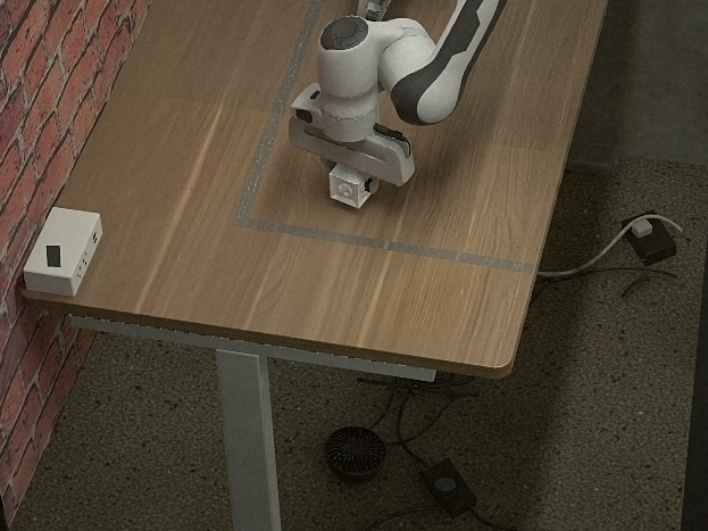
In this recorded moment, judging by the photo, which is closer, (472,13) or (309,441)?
(472,13)

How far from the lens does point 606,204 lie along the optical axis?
4985mm

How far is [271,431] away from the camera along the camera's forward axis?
3.678 m

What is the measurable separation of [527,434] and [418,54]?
128.4cm

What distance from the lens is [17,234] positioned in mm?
3564

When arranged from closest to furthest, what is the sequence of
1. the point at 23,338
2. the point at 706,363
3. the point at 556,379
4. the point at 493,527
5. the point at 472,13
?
the point at 472,13 → the point at 23,338 → the point at 706,363 → the point at 493,527 → the point at 556,379

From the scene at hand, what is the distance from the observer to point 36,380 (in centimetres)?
371.2

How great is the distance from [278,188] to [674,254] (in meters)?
1.382

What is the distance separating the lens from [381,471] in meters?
4.502

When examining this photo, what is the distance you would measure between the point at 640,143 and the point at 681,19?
1.153 ft

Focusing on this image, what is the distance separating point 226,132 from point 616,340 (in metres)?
1.207

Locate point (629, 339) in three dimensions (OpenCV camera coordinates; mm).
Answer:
(537, 144, 4715)

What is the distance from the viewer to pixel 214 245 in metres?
3.629

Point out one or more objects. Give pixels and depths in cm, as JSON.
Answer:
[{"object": "small floor fan", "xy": [365, 458], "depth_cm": 446.4}, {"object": "white power outlet box", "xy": [50, 272], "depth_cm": 353.6}]

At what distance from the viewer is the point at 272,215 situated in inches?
144.46

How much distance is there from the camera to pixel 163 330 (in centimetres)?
354.6

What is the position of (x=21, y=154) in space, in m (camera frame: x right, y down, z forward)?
(-0.486, -0.163, 3.527)

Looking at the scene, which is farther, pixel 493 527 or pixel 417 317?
pixel 493 527
